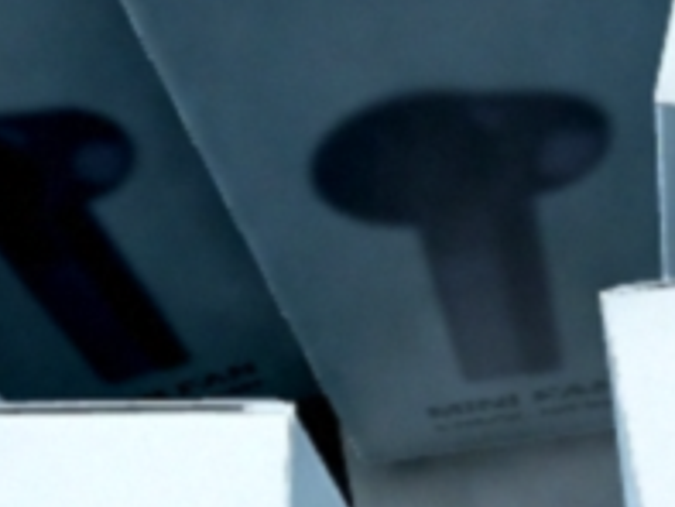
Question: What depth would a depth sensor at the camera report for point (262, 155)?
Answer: Close to 8.6in.

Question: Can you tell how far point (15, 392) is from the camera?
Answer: About 11.9in from the camera.

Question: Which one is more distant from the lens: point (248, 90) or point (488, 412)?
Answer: I'd go with point (488, 412).

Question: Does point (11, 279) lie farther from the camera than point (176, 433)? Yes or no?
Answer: Yes.

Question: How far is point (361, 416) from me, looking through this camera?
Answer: Somewhere near 11.9in.

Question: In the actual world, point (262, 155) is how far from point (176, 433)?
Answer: Roughly 3.6in.

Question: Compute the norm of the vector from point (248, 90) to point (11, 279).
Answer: Straight line: 3.3in.

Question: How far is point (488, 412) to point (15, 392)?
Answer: It's about 3.8in.

